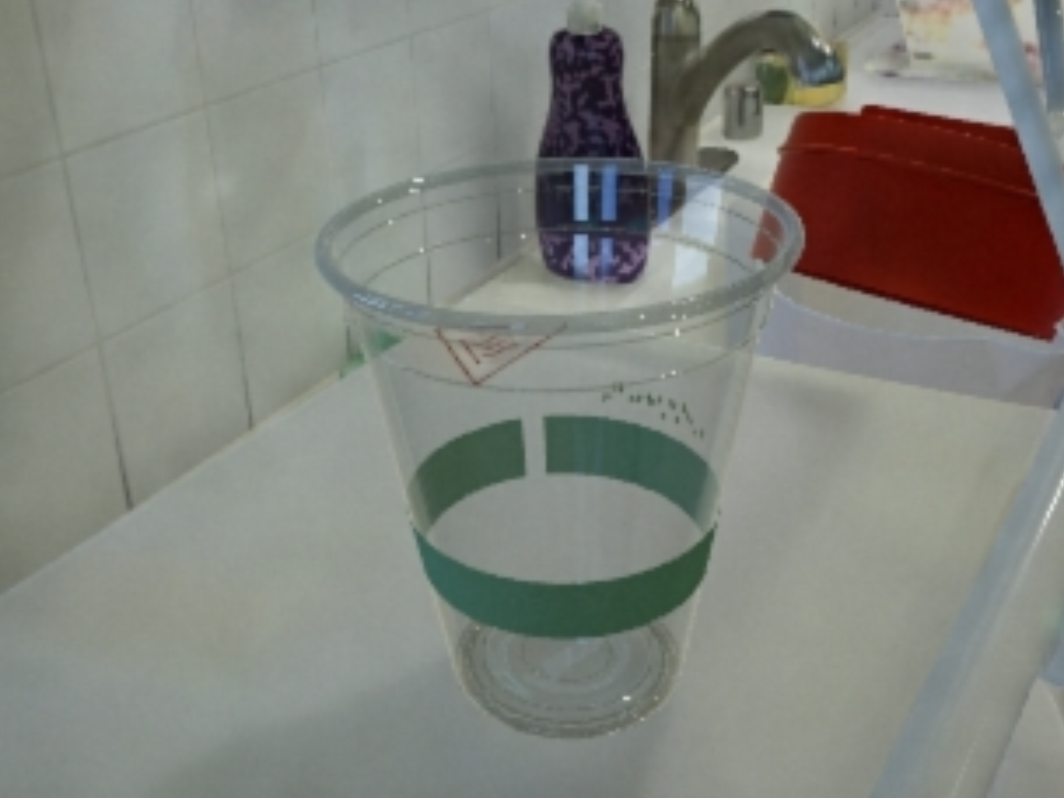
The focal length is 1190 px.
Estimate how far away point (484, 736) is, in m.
0.259
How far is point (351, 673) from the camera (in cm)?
28.1
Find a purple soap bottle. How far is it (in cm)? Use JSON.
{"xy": [600, 113], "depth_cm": 95.6}
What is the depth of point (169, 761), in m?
0.258
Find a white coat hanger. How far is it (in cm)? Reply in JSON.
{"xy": [974, 715], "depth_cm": 9.7}
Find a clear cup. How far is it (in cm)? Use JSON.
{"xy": [540, 446], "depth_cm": 20.7}
